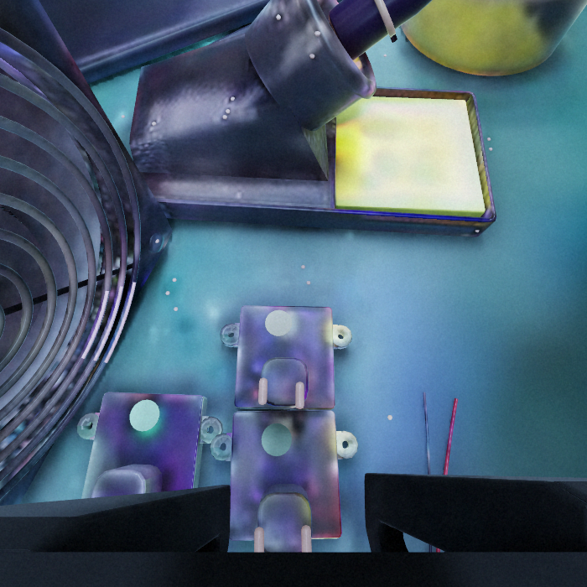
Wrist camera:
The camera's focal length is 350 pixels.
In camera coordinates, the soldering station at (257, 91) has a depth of 12.2 cm.
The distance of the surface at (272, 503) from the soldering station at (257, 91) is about 13.0 cm.
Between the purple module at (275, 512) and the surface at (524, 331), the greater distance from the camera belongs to the surface at (524, 331).
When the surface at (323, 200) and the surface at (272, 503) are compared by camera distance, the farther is the surface at (323, 200).
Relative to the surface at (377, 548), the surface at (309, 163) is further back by 5.5 cm.
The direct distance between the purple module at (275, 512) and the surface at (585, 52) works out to 27.5 cm.
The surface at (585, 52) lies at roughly 19.7 cm from the camera.
